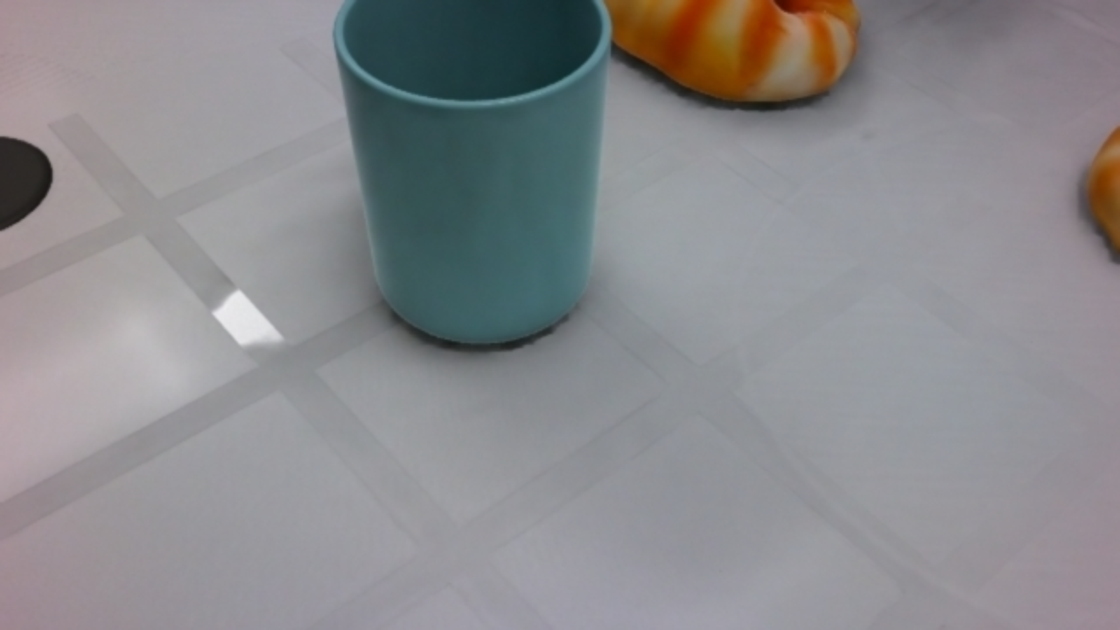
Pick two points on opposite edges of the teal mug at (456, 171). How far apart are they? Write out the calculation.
Actual size: about 7.0 cm
Opposite edges: (357, 171), (600, 171)
Size in pixels = 600 - 357 = 243 px
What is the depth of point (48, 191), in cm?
42.6
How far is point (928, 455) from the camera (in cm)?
35.0
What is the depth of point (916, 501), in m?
0.34
